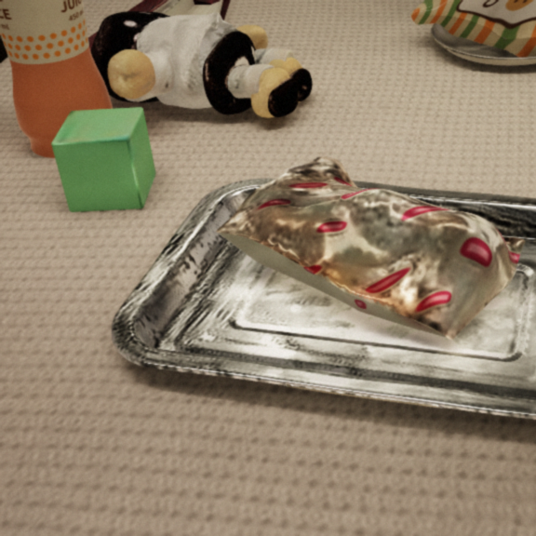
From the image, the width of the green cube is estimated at 0.067 meters.
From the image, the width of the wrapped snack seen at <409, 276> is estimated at 0.065 meters.
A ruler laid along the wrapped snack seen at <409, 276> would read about 0.150 meters.
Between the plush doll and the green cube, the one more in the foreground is the green cube.
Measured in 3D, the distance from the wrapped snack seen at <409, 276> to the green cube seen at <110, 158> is 0.226 meters.
